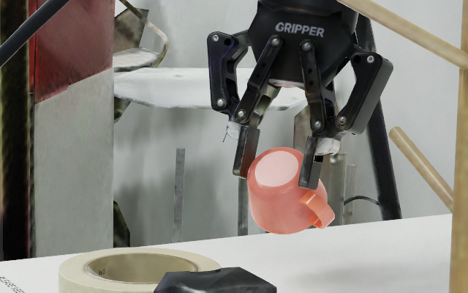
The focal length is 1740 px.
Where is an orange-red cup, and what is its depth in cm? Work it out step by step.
Pixel: (282, 195)
Opposite edges: (282, 147), (295, 232)
Size in the image = √((295 − 282)² + (232 − 147)²) = 86 px
Actual size ≈ 6.3 cm
Distance = focal length × actual size / size in the image = 1740 × 6.3 / 86 = 127.5 cm
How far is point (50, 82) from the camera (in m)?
1.97
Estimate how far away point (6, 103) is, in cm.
162.1
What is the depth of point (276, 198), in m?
1.25
